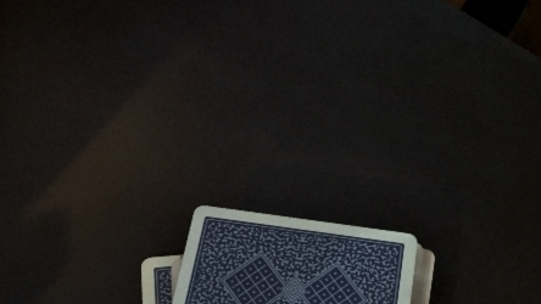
> What depth would a depth sensor at the camera report for point (x=396, y=125)?
about 19.5 inches
> distance point (x=396, y=125) and point (x=40, y=213)
about 6.1 inches
> How far into the scene is point (x=251, y=153), counting from the camera?
about 19.2 inches
> In this picture, how far from the camera is point (x=40, y=213)?
about 18.6 inches
> what is distance of point (x=23, y=268) to the camera
about 18.1 inches
